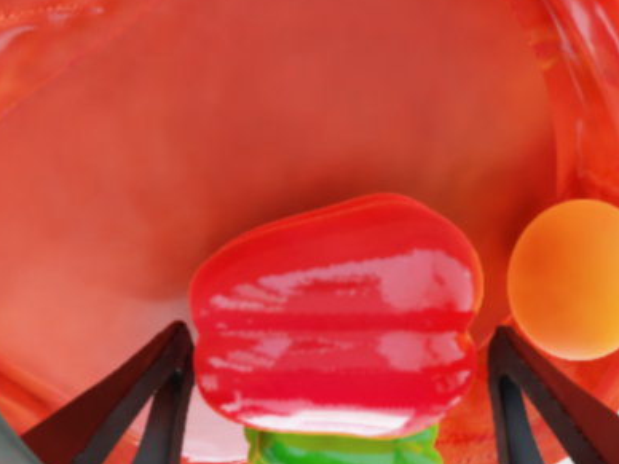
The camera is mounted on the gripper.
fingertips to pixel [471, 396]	16.0 cm.
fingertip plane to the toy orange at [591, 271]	1.9 cm.
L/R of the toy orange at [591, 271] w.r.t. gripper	Right.
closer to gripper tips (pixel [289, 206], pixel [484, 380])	Pixel [289, 206].
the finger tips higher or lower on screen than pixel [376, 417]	Higher.
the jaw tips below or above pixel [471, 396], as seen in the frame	Above.
